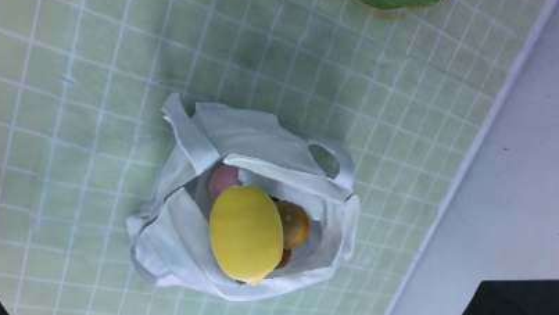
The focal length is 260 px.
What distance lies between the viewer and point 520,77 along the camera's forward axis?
417 mm

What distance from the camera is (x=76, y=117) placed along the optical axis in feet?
0.815

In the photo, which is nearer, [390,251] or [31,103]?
[31,103]

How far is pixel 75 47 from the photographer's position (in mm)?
229

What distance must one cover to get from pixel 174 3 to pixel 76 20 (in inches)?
3.78

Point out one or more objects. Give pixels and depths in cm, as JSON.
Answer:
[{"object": "yellow lemon", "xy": [255, 247], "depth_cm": 19.5}, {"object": "white cloth bag", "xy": [156, 242], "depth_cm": 23.3}]

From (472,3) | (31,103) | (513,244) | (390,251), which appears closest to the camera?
(31,103)

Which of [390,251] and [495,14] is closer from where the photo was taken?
[495,14]

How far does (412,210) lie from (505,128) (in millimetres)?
177

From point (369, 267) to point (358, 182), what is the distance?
0.159 metres

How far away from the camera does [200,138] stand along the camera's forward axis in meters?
0.196

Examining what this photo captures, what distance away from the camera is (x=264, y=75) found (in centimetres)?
29.9

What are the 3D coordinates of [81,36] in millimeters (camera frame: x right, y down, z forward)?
(-201, -122, 228)

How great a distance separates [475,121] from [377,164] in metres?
0.167

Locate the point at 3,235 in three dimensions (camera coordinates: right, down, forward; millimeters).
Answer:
(-317, 88, 261)

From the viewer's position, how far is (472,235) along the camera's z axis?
423mm

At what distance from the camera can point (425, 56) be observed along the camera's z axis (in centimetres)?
35.9

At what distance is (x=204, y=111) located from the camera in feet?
0.824
